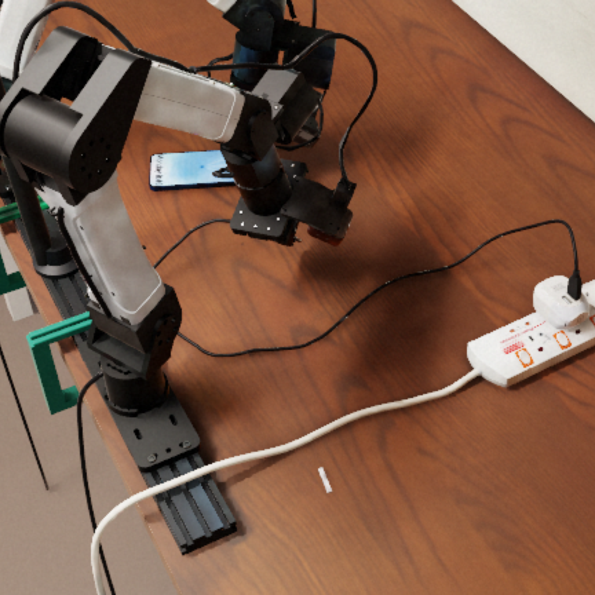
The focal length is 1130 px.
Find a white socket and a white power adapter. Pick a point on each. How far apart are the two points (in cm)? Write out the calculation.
White socket: pixel (492, 356), depth ~ 128.0 cm
White power adapter: pixel (561, 305), depth ~ 129.1 cm
Difference in the image plane ~ 9.9 cm
Depth difference = 129.1 - 128.0 = 1.1 cm
Distance = sqrt(difference in the image plane**2 + depth difference**2) = sqrt(9.9**2 + 1.1**2) = 10.0 cm
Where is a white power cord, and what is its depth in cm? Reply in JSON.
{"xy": [205, 468], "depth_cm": 116.4}
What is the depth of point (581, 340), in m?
1.306
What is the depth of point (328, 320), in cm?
135.6
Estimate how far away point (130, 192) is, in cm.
152.2
